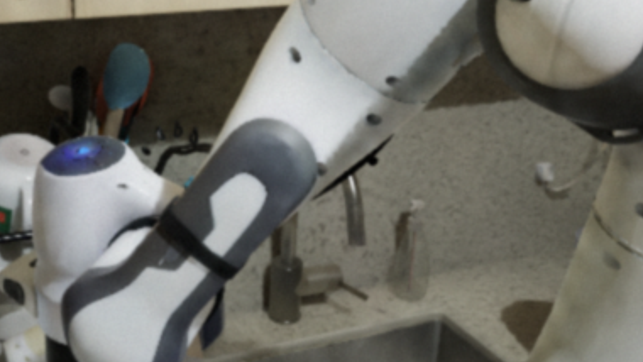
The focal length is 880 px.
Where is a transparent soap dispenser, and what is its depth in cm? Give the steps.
Position in the image: (412, 263)
Endpoints: (409, 301), (415, 232)
Apparent size = sqrt((415 - 409)^2 + (301 - 232)^2) = 69 px
True size ≈ 12.6 cm
Depth = focal length * true size / apparent size = 880 * 12.6 / 69 = 160.7 cm
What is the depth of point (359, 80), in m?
0.526
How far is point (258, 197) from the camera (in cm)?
54.9
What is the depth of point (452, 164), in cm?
157.3
